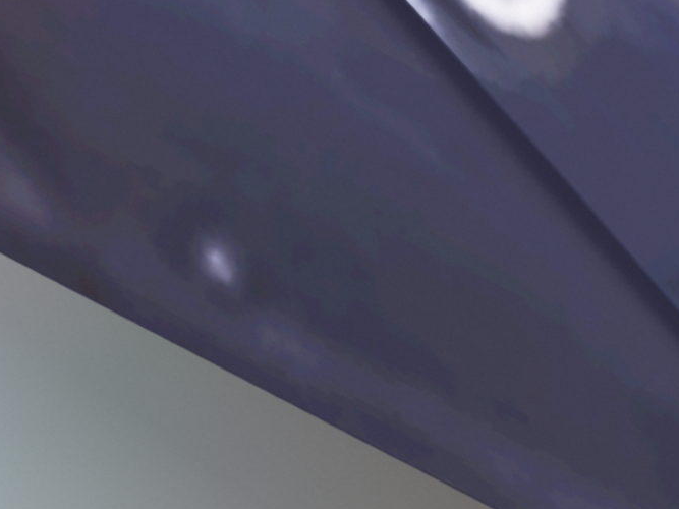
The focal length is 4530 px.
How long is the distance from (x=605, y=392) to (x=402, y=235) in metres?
0.03

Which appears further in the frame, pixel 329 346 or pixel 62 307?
pixel 62 307

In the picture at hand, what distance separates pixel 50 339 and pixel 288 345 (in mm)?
83

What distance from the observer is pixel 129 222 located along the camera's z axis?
504 mm

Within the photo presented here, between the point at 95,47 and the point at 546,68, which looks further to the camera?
the point at 546,68

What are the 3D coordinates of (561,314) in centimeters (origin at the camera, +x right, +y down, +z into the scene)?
(2.6, 0.7, 53.3)

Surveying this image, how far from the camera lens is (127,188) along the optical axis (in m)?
0.51

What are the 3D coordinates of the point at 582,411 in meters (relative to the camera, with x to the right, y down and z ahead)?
(0.028, 0.018, 0.528)

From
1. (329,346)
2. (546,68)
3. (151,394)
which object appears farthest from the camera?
(151,394)

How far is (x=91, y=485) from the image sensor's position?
0.60 m

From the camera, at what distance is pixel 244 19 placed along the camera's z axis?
0.53 meters

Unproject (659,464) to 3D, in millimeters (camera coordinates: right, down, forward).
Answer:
(37, 25, 531)

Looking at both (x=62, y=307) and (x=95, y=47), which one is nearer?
(x=95, y=47)

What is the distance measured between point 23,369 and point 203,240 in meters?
0.09

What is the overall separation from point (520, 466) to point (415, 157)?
0.04m

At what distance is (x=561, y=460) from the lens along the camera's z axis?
0.52 metres

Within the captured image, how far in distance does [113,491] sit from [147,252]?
0.11m

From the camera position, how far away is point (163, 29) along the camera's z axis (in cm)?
52.0

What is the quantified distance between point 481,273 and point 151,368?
0.226ft

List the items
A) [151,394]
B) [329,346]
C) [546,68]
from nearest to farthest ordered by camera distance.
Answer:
[329,346] → [546,68] → [151,394]

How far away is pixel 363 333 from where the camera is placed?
0.52 meters

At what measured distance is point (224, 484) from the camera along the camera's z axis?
595 mm

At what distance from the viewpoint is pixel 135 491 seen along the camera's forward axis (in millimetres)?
603
